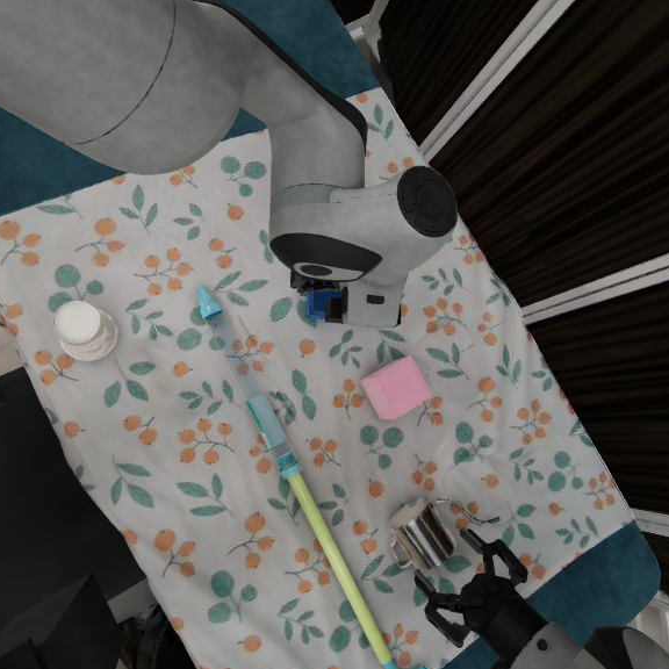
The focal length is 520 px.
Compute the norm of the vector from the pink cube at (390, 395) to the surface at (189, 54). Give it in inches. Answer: That's roughly 22.3 inches.
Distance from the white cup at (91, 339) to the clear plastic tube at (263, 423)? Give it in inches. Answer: Looks like 10.0 inches.
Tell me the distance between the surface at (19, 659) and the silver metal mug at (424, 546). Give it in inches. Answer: About 21.0 inches.
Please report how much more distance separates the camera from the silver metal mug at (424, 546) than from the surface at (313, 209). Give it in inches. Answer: Depth difference is 10.5 inches.
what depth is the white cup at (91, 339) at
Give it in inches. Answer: Approximately 26.1 inches.
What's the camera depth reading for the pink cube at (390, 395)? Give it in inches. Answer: Estimated at 30.3 inches.
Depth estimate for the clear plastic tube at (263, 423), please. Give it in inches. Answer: Its depth is about 29.7 inches.
